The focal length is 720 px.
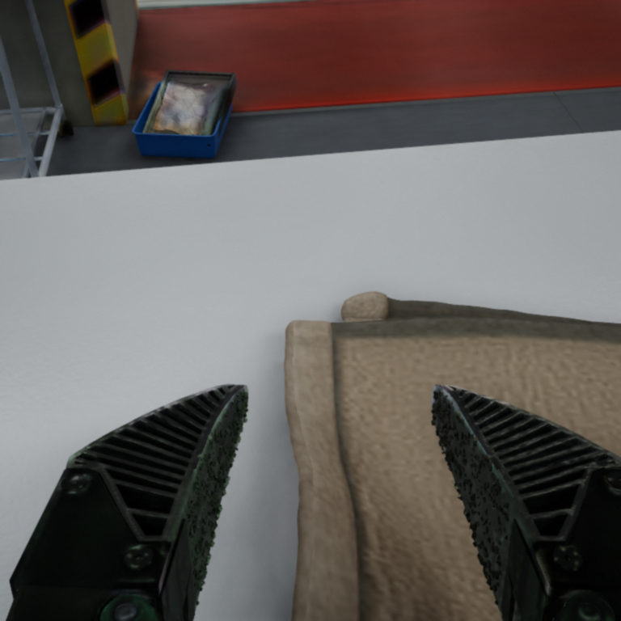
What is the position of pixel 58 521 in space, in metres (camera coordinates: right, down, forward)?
(-0.046, 0.038, 0.130)

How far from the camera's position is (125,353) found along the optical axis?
26.1cm

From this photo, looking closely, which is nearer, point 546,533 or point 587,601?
point 587,601

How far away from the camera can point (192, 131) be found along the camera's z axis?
1825mm

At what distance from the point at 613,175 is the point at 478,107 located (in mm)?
1787

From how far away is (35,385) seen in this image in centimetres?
25.0

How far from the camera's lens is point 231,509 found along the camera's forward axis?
0.216 m

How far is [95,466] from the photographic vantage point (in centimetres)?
14.5

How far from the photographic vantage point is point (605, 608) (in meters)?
0.111

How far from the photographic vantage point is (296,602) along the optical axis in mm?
160

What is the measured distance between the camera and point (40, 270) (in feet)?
0.964

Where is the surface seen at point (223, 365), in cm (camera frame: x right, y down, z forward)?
(-3.1, 2.0, 25.7)

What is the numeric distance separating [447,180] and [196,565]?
24.2 cm

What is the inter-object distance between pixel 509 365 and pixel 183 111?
1.744 m

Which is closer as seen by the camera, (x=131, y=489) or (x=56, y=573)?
(x=56, y=573)

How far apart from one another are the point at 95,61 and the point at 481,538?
6.260ft

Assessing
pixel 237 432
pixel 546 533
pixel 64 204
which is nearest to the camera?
pixel 546 533
